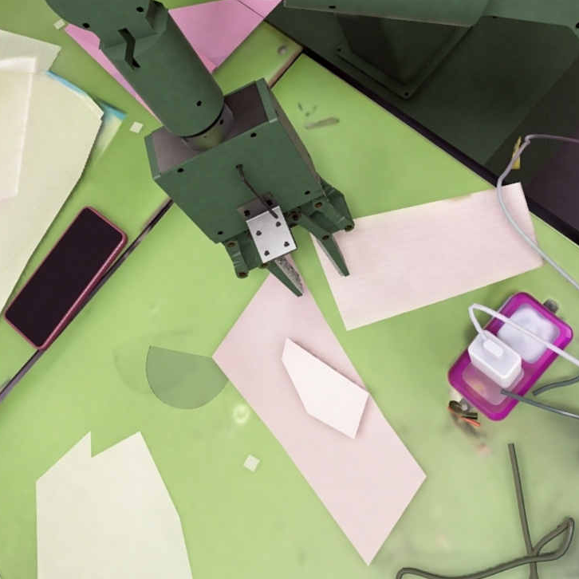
[request] Depth check: which is nearer the camera, the translucent semicircular sheet located at 172,384 or the black cord located at 532,558?
[reply] black cord
[request] I'd like to know the distance between the black phone located at 39,327 and the cream paper sheet located at 127,529. Measure in cm. Round it. Just the number.
[reply] 24
[request] Give the depth of the pale pink paper located at 351,439 relative to the camera. Measure in cm. Round it. Just the number.
[reply] 68
[request] Is the black phone located at 39,327 less than 34 centimetres away from where the picture was taken?
[reply] no
[request] Is the surface at 324,20 nearer the camera than the cream paper sheet located at 127,529, or is it the reverse?
[reply] cream paper sheet located at 127,529
